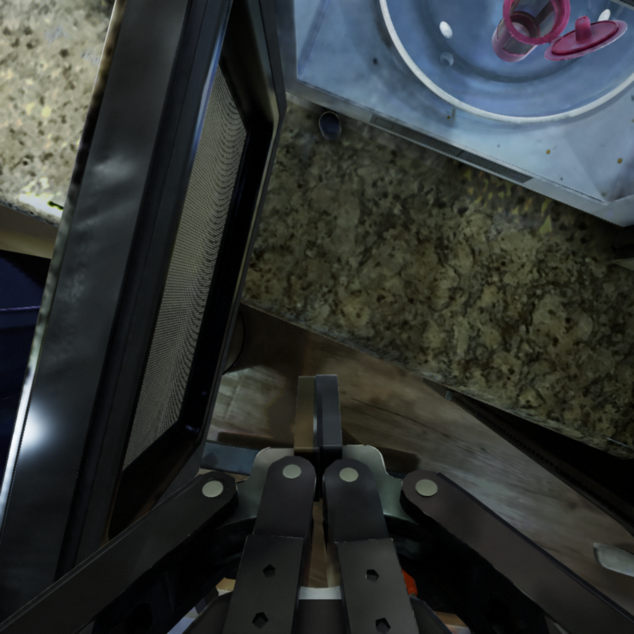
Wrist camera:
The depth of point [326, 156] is 45.8 centimetres.
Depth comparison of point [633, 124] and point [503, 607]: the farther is point [633, 124].
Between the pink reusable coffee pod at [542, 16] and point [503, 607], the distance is 43.6 centimetres.
